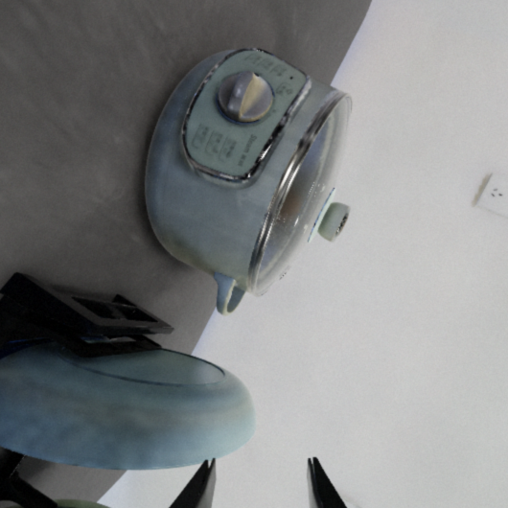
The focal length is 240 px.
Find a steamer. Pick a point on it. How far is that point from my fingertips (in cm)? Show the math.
Where the fingertips would meet: at (261, 462), depth ≈ 9.9 cm
Steamer: at (194, 165), depth ≈ 17.6 cm
Forward = object depth − fingertip depth = 17.6 − 9.9 = 7.7 cm
Right of the fingertips ≈ -5.3 cm
Down from the fingertips ≈ -15.1 cm
Distance = √(forward² + right² + down²) = √(7.7² + (-5.3)² + (-15.1)²) = 17.8 cm
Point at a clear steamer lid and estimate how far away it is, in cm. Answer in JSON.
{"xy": [319, 170], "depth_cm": 20.1}
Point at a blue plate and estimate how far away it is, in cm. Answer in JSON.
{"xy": [46, 401], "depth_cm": 11.7}
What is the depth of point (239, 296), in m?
0.30
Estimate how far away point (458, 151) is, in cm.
58.8
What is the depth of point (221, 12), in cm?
22.6
